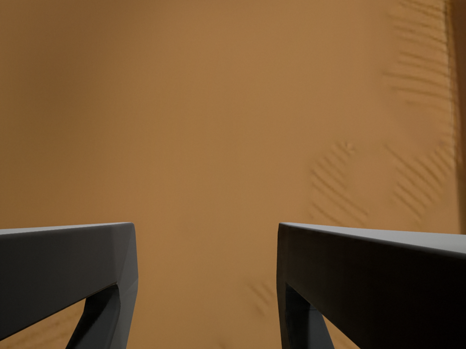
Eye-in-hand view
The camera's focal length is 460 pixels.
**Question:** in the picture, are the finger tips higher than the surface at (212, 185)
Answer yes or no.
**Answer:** no

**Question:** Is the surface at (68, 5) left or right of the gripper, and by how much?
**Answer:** left: 68 mm

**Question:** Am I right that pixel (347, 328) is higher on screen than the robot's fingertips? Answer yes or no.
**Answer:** no

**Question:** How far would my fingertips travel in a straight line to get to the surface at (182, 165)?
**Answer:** 110 mm

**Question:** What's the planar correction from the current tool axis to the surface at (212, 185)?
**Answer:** left: 4 mm / down: 20 mm

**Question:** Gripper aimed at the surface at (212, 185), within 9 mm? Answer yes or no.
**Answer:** no

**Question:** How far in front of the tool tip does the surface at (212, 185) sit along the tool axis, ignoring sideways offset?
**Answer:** 106 mm

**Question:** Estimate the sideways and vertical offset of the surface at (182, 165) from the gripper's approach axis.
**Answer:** left: 17 mm / down: 12 mm

